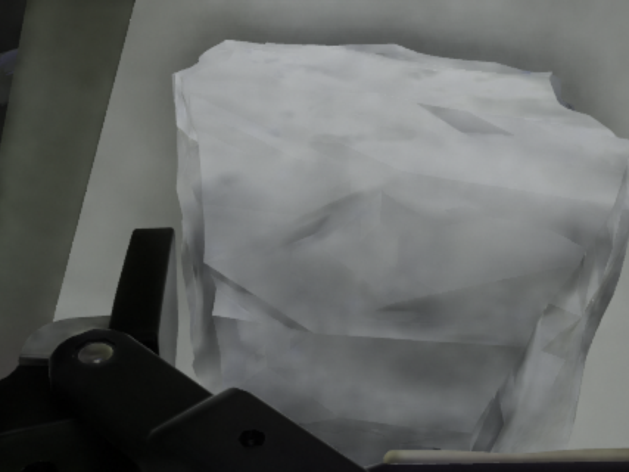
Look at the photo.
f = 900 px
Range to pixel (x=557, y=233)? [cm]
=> 14.0 centimeters, roughly.
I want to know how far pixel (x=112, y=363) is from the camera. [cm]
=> Around 10.9 centimeters.
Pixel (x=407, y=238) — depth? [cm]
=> Roughly 14.3 centimeters from the viewpoint.
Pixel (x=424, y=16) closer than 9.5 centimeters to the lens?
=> no
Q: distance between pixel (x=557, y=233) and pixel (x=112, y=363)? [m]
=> It comes to 0.071 meters.
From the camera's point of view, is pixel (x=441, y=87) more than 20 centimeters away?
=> no
